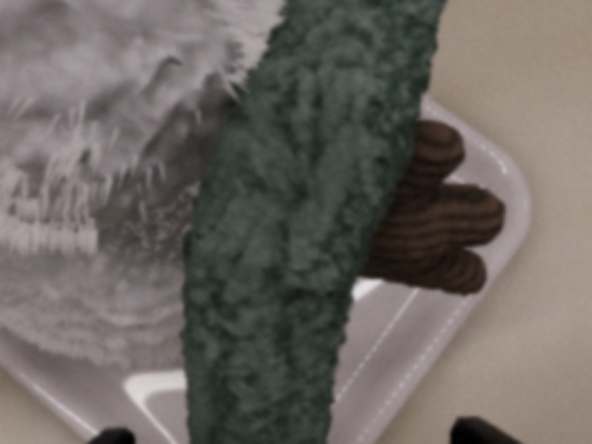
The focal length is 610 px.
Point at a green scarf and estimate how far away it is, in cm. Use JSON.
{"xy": [337, 157], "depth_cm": 10.0}
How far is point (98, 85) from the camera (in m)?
0.089
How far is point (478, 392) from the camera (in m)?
0.245
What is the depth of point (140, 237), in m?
0.153
